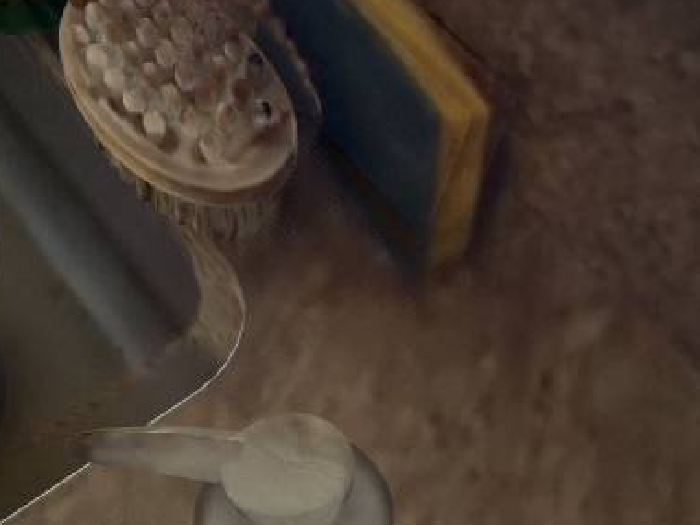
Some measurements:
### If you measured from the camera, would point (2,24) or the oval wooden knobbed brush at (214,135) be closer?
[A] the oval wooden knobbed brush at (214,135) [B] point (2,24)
A

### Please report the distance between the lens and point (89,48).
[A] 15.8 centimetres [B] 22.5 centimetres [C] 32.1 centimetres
C

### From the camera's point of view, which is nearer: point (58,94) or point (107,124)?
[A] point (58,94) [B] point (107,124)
B

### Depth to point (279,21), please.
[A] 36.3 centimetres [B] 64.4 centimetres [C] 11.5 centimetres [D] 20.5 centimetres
A

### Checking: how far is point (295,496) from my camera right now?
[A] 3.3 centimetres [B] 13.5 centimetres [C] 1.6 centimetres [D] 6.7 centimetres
B

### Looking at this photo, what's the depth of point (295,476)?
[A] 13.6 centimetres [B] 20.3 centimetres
A

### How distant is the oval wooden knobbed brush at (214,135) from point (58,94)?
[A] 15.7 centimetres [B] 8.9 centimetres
A

